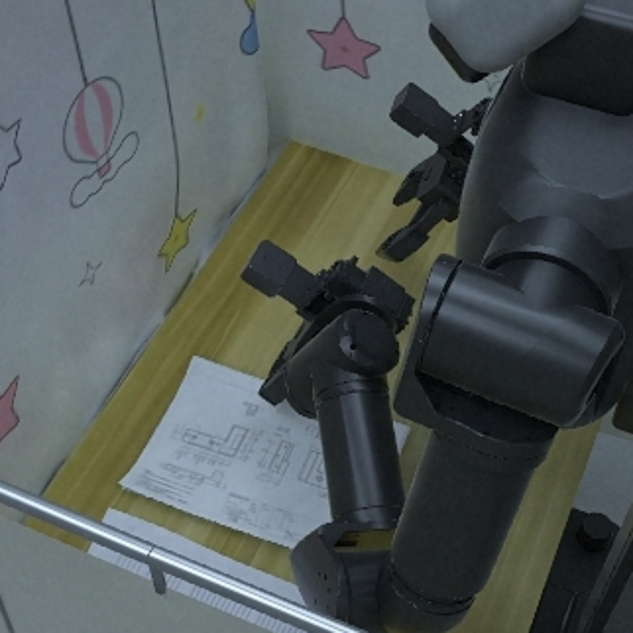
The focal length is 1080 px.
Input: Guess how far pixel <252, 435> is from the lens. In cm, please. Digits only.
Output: 136.9
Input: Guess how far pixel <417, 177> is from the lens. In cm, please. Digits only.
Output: 143.1
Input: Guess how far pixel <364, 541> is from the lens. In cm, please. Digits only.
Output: 101.5
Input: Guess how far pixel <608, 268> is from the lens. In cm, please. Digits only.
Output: 77.5
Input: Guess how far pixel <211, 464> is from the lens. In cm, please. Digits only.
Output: 134.1
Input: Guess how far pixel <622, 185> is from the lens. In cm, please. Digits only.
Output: 78.2
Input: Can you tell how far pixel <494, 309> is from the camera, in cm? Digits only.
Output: 74.0
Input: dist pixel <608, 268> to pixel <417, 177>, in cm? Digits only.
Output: 67.6
